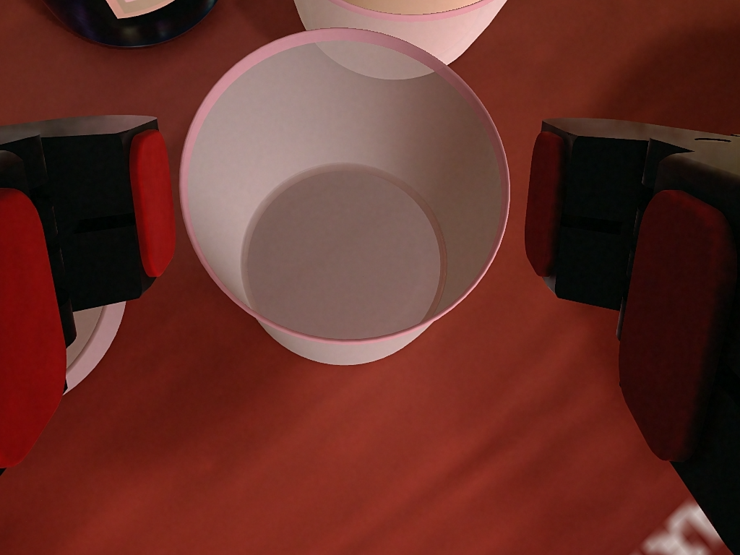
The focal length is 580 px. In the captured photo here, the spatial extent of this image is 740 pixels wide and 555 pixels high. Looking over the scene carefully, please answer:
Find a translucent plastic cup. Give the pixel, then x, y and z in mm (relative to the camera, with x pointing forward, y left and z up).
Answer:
(277,139), at (223, 35, 53)

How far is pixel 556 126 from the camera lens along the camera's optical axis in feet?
0.471

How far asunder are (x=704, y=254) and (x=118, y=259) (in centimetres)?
11.5

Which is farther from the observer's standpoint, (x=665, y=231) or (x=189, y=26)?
(x=189, y=26)

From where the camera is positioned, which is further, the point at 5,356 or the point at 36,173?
the point at 36,173

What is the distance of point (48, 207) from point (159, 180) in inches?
1.47

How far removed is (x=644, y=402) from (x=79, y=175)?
0.114 m

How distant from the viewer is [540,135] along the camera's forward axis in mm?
148

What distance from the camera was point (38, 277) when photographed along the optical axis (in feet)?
0.278

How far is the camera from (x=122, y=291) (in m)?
0.134

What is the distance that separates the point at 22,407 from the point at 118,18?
0.730 feet

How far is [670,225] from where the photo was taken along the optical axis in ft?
0.254

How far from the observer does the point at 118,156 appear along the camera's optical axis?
0.410 feet

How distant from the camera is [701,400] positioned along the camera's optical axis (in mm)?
70

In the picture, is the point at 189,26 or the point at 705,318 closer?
the point at 705,318

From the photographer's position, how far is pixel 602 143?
12.4 cm

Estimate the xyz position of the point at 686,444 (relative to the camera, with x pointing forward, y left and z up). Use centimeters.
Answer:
(7.2, -3.9, -2.1)

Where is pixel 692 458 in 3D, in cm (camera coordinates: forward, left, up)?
(7.4, -4.1, -2.3)
